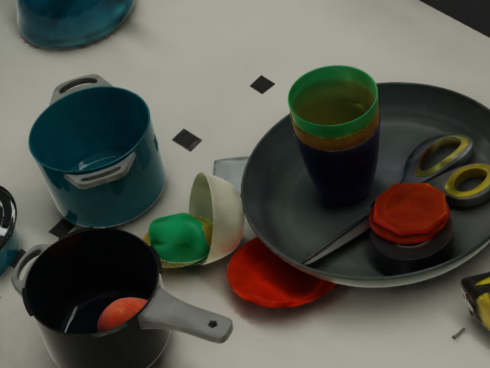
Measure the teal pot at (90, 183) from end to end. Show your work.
Real size ≈ 15.0 cm
Edge pixels: (66, 81), (132, 219)
Size in the image = √((132 - 66)² + (219 - 81)²) = 153 px
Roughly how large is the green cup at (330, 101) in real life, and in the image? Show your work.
Real size ≈ 7.8 cm
Edge pixels: (288, 101), (377, 101)
Size in the image = 377 - 288 = 89 px
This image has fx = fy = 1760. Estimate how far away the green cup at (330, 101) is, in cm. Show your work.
Distance = focal length × real size / size in the image = 1760 × 7.8 / 89 = 154.2 cm
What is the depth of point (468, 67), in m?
1.683
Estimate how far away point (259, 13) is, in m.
1.798
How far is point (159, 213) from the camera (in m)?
1.622
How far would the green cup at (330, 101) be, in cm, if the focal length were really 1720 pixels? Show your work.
Distance = focal length × real size / size in the image = 1720 × 7.8 / 89 = 150.7 cm
